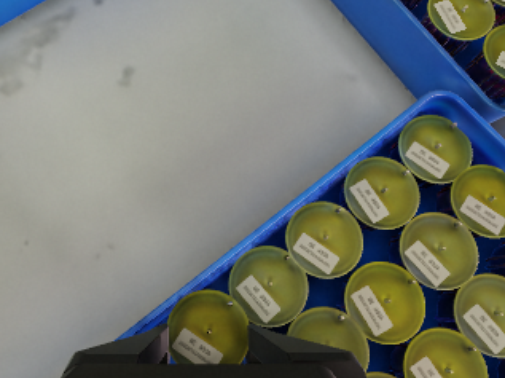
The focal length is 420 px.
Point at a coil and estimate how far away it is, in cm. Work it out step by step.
Position in the image: (217, 334)
Endpoints: (168, 326), (246, 326)
Size in the image = 246 - 168 = 78 px
Actual size ≈ 3.3 cm
Depth = focal length * actual size / size in the image = 420 * 3.3 / 78 = 17.8 cm
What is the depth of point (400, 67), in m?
0.239
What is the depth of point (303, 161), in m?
0.236
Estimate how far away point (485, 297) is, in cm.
18.8
